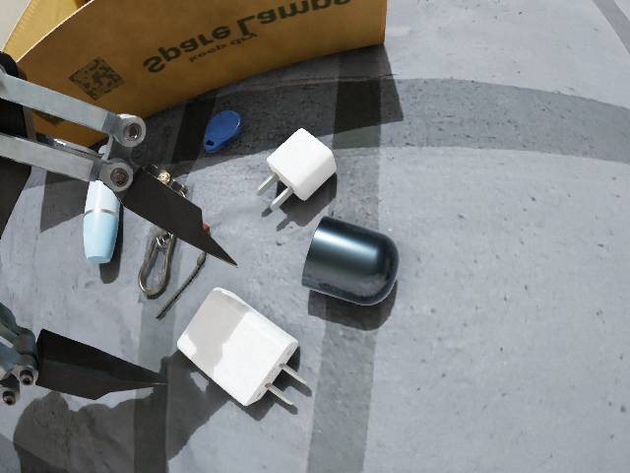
Q1. Could you estimate how far the small white charger plug @ (301, 173) is from the camera? [cm] Answer in a sentence.
A1. The small white charger plug @ (301, 173) is at a depth of 16.1 cm.

Q2. Could you estimate how far the blue key fob @ (221, 128) is from the camera? [cm] Answer in a sentence.
A2. The blue key fob @ (221, 128) is at a depth of 20.1 cm.

Q3. Could you estimate how far the metal keychain @ (157, 235) is from the camera? [cm] Answer in a sentence.
A3. The metal keychain @ (157, 235) is at a depth of 19.0 cm.

Q4. Could you estimate how far the large white charger plug @ (227, 336) is from the camera? [cm] Answer in a sentence.
A4. The large white charger plug @ (227, 336) is at a depth of 14.3 cm.

Q5. Could you estimate how far the spot at pixel (272, 359) is from the camera? [cm] Answer in a sentence.
A5. The spot at pixel (272, 359) is at a depth of 13.7 cm.

Q6. Could you estimate how far the dark glossy rounded cap @ (344, 259) is from the camera? [cm] Answer in a sentence.
A6. The dark glossy rounded cap @ (344, 259) is at a depth of 14.0 cm.

Q7. Estimate how far from the lens the spot at pixel (490, 129) is. [cm] Answer in a sentence.
A7. The spot at pixel (490, 129) is at a depth of 17.7 cm.

Q8. What's the length of the vector from the small white charger plug @ (301, 173) to the spot at pixel (362, 24)? [cm] Answer in a sentence.
A8. The 3D distance between the small white charger plug @ (301, 173) and the spot at pixel (362, 24) comes to 12.2 cm.

